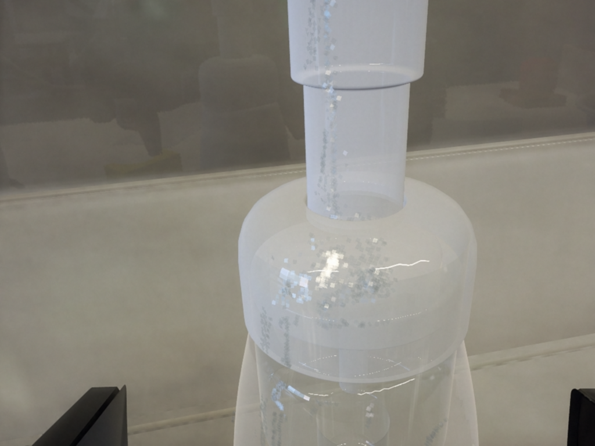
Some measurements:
- Find the depth of point column 282, row 136. Tell me briefly.
- 192mm from the camera.
- What is the depth value of point column 87, row 418? Tell me briefly.
- Somewhere near 84mm.
- Can you tell how much farther the camera is from point column 149, row 363 than from point column 136, row 3? Tell me briefly.
- Just about 49mm.
- Work out how far point column 107, row 419 is from the camera's viewpoint. Answer in a sentence.
- The depth is 87mm.
